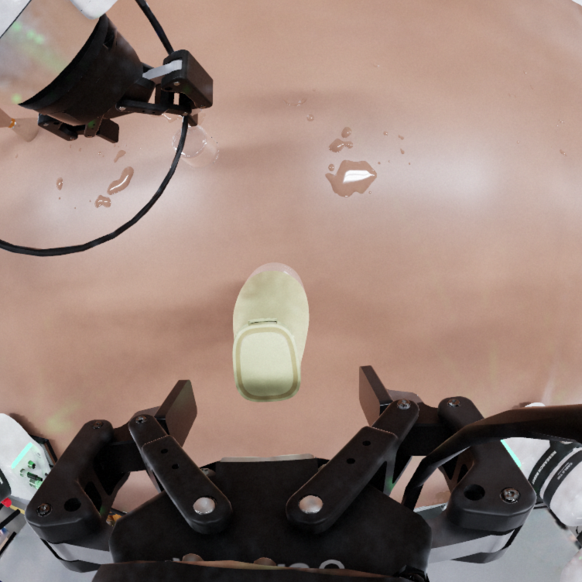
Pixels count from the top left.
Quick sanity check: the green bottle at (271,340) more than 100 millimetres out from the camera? yep
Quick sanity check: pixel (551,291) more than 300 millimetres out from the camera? yep
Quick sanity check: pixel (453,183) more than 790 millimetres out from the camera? nope
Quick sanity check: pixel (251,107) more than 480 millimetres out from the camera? nope
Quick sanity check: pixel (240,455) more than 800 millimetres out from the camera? nope
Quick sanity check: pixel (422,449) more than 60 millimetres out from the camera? yep
